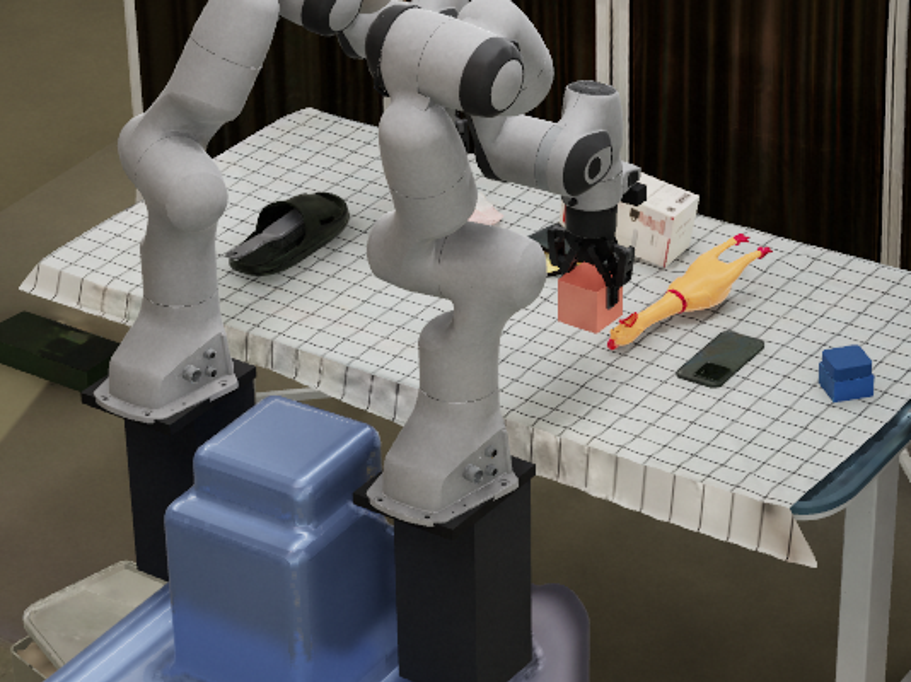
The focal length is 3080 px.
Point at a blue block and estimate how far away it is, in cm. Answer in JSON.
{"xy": [847, 365], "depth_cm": 445.3}
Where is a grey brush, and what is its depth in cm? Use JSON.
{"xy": [292, 231], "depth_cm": 490.9}
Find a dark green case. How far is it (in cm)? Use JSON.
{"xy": [19, 341], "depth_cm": 606.7}
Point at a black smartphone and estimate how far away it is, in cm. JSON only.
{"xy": [719, 369], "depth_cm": 454.8}
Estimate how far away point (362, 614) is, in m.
4.457
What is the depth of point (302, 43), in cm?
555.5
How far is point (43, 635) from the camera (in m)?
5.000
